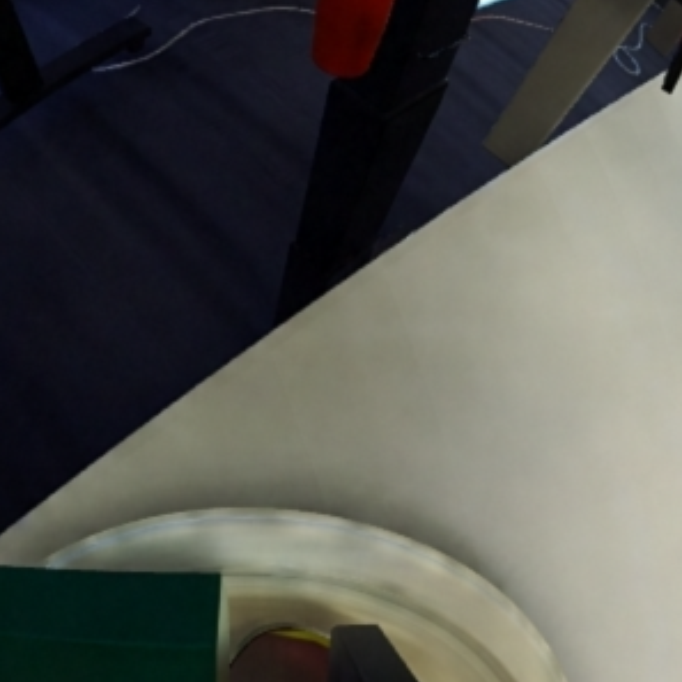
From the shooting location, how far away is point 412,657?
3.73 inches

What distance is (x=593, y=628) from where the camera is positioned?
0.368 ft

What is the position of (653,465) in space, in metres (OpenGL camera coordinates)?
(0.088, -0.029, -0.131)

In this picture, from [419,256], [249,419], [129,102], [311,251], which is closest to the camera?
[249,419]

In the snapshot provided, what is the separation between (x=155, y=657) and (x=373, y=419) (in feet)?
0.239

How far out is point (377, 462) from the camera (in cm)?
11.4

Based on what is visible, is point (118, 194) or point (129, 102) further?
point (129, 102)

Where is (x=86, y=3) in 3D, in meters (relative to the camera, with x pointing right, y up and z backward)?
(-0.603, 0.947, -1.156)

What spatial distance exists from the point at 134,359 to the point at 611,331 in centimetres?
82.6

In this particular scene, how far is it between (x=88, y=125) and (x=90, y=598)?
117.5cm

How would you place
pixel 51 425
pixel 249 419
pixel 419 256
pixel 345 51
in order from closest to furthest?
pixel 249 419 < pixel 419 256 < pixel 345 51 < pixel 51 425

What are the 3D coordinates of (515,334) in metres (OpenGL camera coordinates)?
(0.044, 0.003, -0.133)

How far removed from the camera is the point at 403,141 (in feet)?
1.214

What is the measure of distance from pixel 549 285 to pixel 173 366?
79.7cm

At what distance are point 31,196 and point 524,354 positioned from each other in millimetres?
1061

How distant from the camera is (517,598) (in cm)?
11.0

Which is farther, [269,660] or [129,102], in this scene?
[129,102]

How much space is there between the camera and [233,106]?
3.560 ft

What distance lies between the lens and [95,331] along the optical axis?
2.804 ft

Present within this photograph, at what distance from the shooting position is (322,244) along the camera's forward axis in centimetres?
48.0

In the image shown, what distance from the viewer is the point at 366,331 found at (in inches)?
4.86

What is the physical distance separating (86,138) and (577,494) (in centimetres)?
113.9

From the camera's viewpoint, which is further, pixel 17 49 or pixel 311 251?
pixel 17 49
